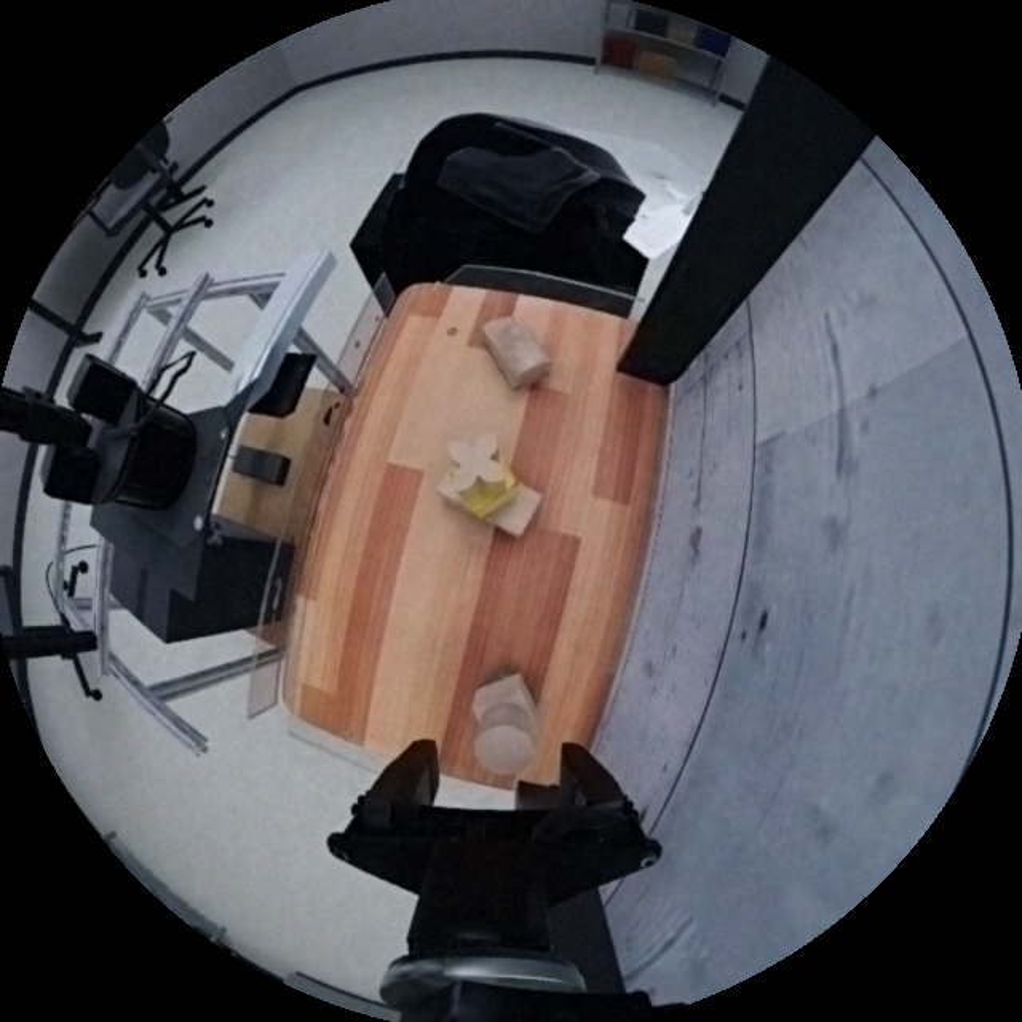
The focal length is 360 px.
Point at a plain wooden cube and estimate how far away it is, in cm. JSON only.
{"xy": [499, 693], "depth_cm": 18.2}
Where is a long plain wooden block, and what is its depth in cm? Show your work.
Pixel: (507, 516)
Opposite edges: (501, 529), (526, 485)
Size in pixels = √((526 - 501)² + (529 - 485)²) = 51 px
Actual size ≈ 3.1 cm
Depth = focal length · actual size / size in pixels = 360 · 3.1 / 51 = 21.9 cm
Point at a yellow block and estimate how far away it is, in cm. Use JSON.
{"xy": [492, 500], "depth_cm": 19.1}
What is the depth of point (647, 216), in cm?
35.1
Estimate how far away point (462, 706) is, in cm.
23.0
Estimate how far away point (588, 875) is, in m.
0.064
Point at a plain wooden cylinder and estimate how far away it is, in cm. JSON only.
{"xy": [510, 733], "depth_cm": 14.5}
